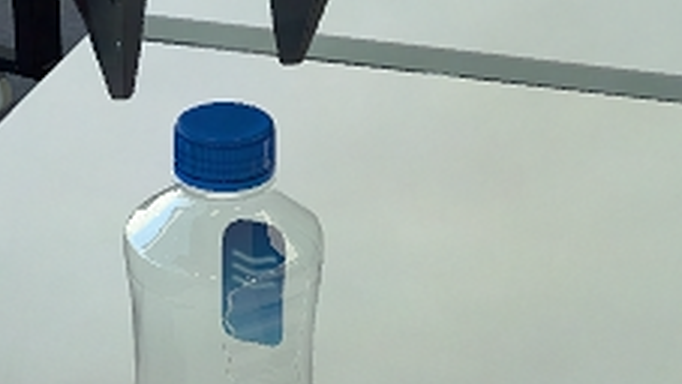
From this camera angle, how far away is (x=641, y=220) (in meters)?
0.726

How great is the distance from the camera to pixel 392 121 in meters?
0.814

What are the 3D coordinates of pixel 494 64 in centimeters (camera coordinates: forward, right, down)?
(90.5, 9.0, -7.6)

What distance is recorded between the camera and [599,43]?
3.019 ft

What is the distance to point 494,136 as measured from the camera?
31.55 inches

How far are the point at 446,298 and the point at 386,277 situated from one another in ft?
0.097

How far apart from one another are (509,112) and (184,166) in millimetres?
397

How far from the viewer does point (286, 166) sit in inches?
30.01

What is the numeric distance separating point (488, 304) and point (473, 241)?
5.4cm

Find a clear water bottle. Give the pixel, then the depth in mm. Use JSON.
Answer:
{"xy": [241, 301], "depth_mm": 457}

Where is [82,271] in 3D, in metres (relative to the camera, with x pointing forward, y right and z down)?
(0.664, -0.115, 0.036)

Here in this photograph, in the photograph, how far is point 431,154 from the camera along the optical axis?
780 mm

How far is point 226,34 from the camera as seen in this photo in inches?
36.86

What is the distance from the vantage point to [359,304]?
0.650 metres
